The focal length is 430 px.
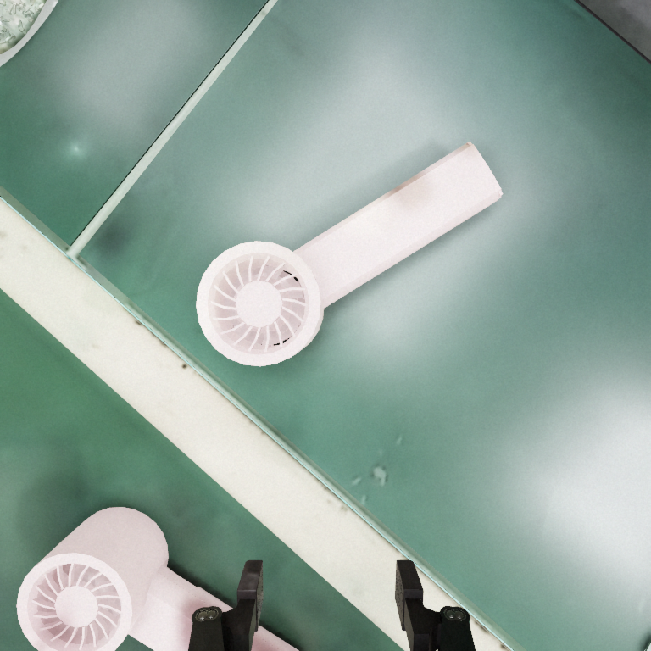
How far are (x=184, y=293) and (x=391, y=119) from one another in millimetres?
158

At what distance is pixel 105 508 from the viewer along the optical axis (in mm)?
267

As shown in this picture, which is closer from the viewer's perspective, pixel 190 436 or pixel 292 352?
pixel 292 352

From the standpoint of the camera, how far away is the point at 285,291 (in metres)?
0.205

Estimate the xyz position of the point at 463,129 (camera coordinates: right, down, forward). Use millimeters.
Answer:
(79, -112, 242)

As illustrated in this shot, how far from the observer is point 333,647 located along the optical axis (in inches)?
10.31

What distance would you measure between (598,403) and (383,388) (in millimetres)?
123

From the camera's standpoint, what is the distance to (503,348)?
0.806 feet

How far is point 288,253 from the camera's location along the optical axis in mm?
203

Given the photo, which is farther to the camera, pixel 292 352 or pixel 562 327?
pixel 562 327

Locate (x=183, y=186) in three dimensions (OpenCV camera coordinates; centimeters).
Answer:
(-8.5, -8.3, 25.3)

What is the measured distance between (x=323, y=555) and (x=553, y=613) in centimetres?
13.9

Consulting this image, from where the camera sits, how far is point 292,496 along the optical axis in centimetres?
25.7

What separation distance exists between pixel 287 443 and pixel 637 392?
0.204m

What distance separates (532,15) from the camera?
0.238 meters

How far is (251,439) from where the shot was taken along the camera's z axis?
25.7cm
